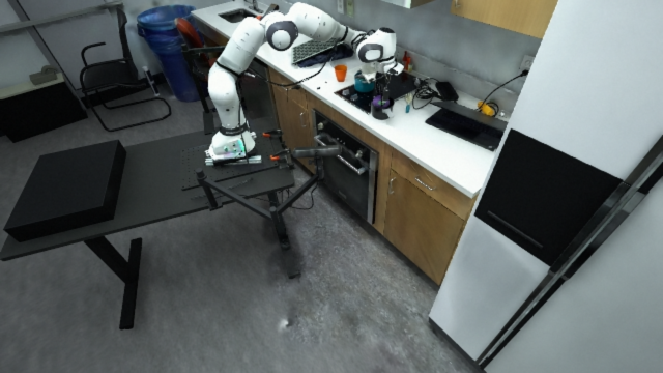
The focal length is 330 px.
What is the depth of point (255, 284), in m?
2.02
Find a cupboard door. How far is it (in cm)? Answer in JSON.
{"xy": [419, 237], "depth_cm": 177.3}
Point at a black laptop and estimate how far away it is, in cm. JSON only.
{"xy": [473, 130], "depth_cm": 154.8}
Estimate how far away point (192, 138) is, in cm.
178.3
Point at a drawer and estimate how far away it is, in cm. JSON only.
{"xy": [444, 197], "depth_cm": 145.3}
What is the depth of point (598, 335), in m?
0.94
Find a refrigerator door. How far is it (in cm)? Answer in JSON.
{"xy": [537, 174], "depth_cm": 86.8}
